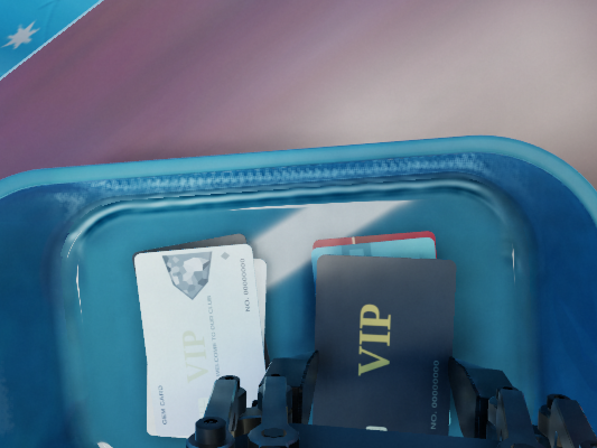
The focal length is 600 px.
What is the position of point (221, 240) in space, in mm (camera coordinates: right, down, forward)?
(-35, 7, 270)

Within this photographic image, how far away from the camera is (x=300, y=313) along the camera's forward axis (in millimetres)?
270

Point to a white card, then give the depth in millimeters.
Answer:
(260, 278), 267 millimeters

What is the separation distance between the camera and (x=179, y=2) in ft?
0.893

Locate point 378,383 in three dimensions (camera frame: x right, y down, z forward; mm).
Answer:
(32, 63, 235)

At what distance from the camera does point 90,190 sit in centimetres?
24.0

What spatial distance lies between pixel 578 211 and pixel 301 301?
0.125m

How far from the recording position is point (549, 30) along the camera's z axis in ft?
0.834

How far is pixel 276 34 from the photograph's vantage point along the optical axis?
0.268 metres

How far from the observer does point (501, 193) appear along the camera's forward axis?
25.0cm

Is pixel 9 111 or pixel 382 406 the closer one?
pixel 382 406

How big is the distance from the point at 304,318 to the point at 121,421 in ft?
0.333

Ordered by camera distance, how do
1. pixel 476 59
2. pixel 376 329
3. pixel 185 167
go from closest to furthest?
pixel 185 167, pixel 376 329, pixel 476 59

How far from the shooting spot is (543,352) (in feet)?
0.817

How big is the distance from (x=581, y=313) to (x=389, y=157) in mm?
91

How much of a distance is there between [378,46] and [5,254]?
179mm

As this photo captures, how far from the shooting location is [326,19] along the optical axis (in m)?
0.265

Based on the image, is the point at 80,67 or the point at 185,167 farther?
the point at 80,67
